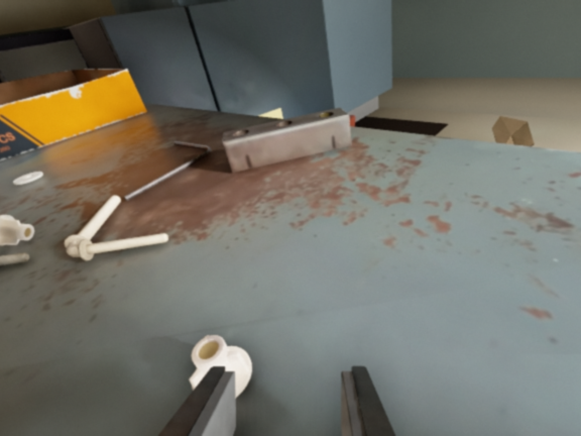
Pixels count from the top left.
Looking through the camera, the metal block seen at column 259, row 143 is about 286 millimeters away.
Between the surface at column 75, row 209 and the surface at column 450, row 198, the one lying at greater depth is the surface at column 75, row 209.
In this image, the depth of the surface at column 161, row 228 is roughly 238 millimeters.
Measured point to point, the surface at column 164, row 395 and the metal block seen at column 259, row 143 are 211 millimeters apart.
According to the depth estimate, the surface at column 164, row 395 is 128 millimeters from the camera.
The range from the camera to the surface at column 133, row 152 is 408 millimeters.
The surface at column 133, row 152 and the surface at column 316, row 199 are 287 millimeters apart.
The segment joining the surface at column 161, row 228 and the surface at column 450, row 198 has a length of 206 millimeters.
